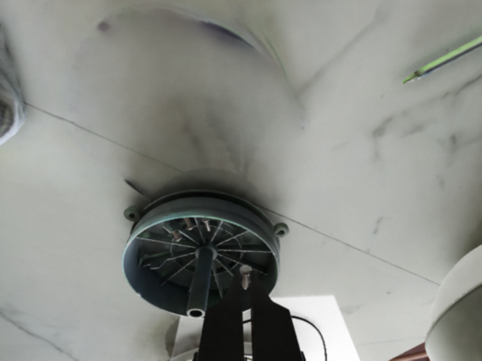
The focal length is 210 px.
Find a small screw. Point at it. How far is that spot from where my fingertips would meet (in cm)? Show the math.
Where the fingertips would meet: at (245, 274), depth ≈ 10.8 cm
Small screw: at (245, 282), depth ≈ 10.6 cm
Forward = object depth - fingertip depth = 10.6 - 10.8 = -0.2 cm
Right of the fingertips ≈ 0.0 cm
Down from the fingertips ≈ 0.3 cm
Straight-line distance = √(forward² + right² + down²) = √((-0.2)² + 0.0² + 0.3²) = 0.4 cm
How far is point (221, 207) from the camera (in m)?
0.12
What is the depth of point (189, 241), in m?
0.16
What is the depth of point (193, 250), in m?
0.16
